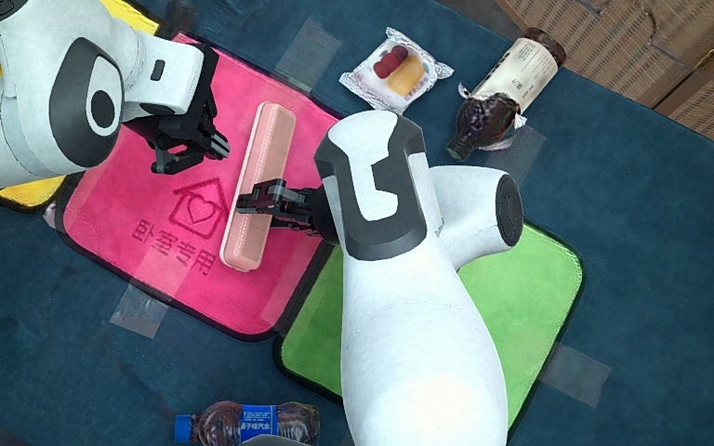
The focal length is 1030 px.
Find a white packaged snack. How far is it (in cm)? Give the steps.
Location: (397, 69)
Edges: (369, 103), (421, 48)
Span in the image = √((421 − 369)² + (103 − 48)²) = 76 px
Physical span ≈ 9.6 cm
Distance from the camera = focal length × physical span / span in the image = 1030 × 9.6 / 76 = 130.1 cm
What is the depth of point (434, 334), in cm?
65.3
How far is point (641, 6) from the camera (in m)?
1.76
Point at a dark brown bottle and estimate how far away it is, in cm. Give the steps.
Location: (520, 60)
Edges: (465, 144), (540, 29)
Span in the image = √((540 − 465)² + (144 − 29)²) = 137 px
Physical span ≈ 17.2 cm
Distance from the camera = focal length × physical span / span in the image = 1030 × 17.2 / 137 = 129.3 cm
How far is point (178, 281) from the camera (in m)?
1.19
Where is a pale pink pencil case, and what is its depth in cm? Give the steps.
Location: (268, 130)
Edges: (236, 269), (279, 105)
Span in the image = √((279 − 236)² + (269 − 105)²) = 170 px
Physical span ≈ 19.8 cm
Distance from the camera = focal length × physical span / span in the image = 1030 × 19.8 / 170 = 120.0 cm
